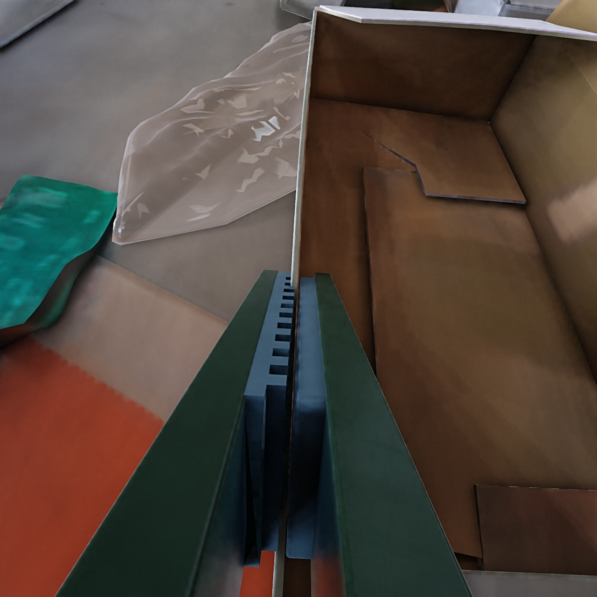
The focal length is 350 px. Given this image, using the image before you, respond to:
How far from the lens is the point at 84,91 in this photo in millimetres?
209

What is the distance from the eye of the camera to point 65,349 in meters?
0.12

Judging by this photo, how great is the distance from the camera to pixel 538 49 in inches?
5.40

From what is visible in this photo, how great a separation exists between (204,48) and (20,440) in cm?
25.2

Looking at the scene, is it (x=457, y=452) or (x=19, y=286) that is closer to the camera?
(x=457, y=452)

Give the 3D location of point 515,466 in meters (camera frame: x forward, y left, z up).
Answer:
(0.087, -0.054, -0.041)

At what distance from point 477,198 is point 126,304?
0.14m

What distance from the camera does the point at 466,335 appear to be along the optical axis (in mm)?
104

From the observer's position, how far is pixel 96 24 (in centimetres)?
25.3

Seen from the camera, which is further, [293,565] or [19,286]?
[19,286]

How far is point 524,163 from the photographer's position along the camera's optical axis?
141mm

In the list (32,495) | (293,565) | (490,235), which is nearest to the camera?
(293,565)

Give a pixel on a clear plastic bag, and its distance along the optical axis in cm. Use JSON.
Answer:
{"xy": [185, 153], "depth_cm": 15.4}

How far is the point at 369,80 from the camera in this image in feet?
0.51

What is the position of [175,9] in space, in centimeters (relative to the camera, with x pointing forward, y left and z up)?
(27.0, 9.4, 22.2)

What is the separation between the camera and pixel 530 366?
10.2cm

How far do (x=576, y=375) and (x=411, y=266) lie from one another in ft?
0.18

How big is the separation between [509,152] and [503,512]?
140 millimetres
